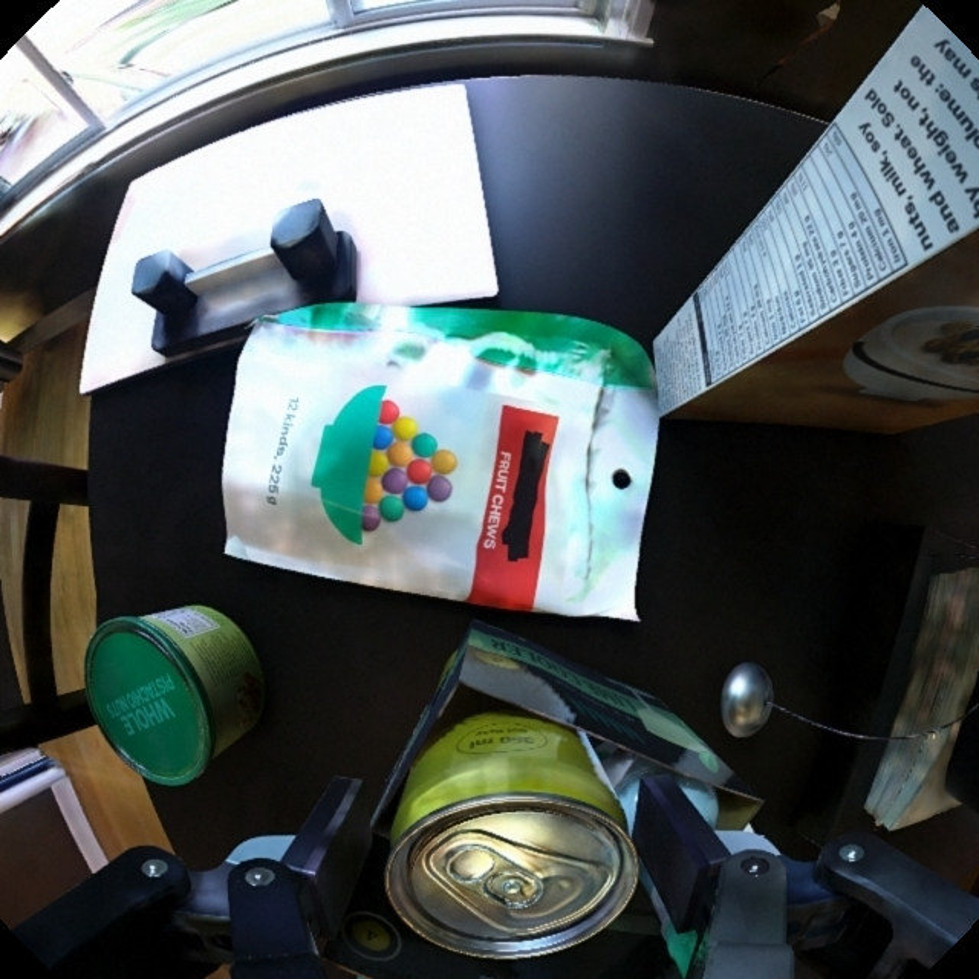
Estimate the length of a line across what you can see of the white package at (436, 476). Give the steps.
Physical span ≈ 14.3 cm
Endpoints: (425, 594), (454, 309)
Span in pixels = √((454 − 425)² + (594 − 309)²) = 286 px
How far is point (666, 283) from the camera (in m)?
0.234
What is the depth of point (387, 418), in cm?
19.4
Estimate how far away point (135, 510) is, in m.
0.221
